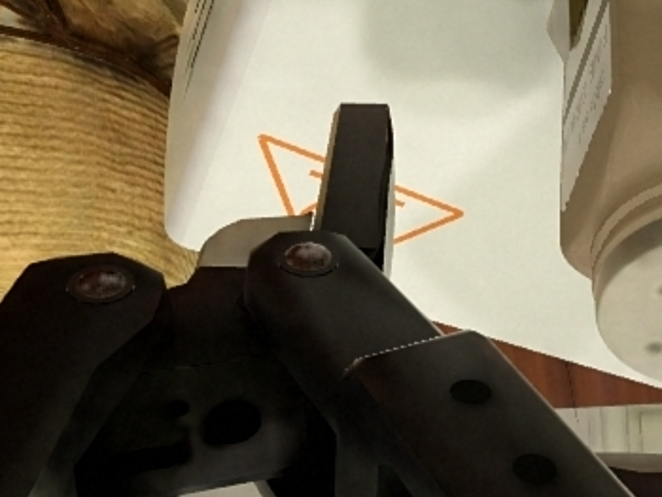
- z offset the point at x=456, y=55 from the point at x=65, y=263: 17 cm
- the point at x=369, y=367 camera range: 10 cm
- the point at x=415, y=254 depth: 34 cm
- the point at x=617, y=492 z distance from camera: 9 cm
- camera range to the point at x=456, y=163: 32 cm
